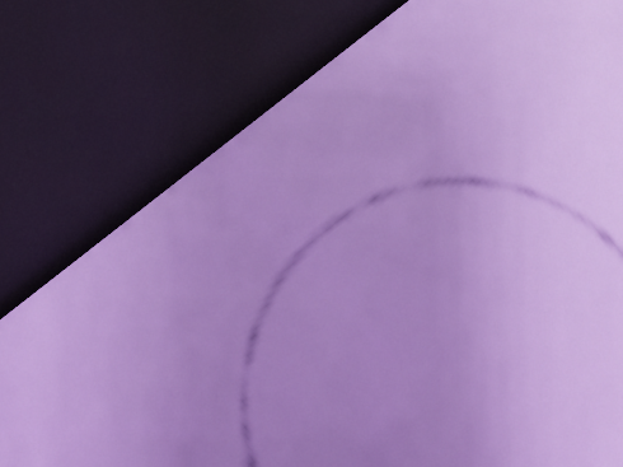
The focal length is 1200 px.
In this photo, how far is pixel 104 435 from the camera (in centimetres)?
17.1

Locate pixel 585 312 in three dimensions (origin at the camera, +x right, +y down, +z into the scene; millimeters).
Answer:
(39, 11, 172)

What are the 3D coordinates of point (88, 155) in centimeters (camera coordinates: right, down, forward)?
(-3.3, -1.2, 18.0)

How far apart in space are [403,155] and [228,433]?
0.152 feet

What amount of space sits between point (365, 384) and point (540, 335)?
26 millimetres

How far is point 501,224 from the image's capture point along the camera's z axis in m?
0.173

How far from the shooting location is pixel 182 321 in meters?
0.172

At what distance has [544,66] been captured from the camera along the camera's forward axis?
0.174 metres

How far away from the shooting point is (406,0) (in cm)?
18.1

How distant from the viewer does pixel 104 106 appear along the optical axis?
180 mm

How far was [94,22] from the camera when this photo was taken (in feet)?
0.594

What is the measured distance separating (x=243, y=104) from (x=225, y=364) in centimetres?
3.9

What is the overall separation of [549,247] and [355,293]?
0.029 meters

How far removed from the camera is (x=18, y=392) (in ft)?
0.563

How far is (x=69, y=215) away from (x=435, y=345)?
5.7 centimetres

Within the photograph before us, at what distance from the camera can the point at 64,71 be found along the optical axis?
181mm

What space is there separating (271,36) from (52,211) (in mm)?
42

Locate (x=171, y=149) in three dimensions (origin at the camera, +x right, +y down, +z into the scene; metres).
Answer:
(-0.021, -0.013, 0.180)
